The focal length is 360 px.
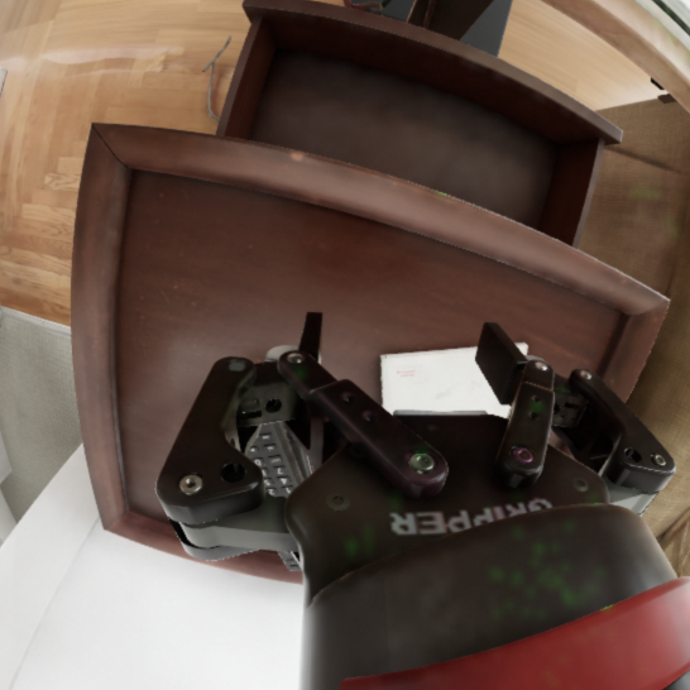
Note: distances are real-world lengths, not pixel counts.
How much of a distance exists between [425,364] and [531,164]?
10.52 inches

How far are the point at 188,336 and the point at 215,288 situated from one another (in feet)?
0.154

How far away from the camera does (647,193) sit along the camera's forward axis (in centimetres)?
44.6

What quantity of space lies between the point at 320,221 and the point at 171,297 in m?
0.129

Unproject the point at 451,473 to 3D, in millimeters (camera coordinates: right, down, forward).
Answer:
(25, 31, 80)

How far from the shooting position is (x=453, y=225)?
0.732 feet

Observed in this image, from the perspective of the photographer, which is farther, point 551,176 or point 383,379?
point 551,176

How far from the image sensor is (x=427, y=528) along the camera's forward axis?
66 millimetres

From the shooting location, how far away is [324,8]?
0.657ft

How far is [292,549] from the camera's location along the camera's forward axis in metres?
0.074

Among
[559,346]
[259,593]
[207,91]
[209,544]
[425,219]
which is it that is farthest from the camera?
[207,91]

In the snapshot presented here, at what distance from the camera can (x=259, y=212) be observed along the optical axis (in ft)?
0.776

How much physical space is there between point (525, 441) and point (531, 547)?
4.8 centimetres

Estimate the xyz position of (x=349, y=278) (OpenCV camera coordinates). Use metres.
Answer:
(0.003, -0.047, 0.257)

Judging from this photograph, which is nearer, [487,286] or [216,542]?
[216,542]

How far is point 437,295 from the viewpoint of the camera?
0.263 meters

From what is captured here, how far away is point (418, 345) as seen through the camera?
27.8 cm

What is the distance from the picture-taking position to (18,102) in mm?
642

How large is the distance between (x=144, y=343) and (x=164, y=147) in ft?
0.518

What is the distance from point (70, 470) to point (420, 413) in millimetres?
688

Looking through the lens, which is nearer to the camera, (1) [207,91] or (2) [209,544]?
(2) [209,544]

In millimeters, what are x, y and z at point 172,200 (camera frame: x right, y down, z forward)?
(-127, -104, 230)

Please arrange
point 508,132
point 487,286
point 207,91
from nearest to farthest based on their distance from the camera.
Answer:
point 487,286
point 508,132
point 207,91
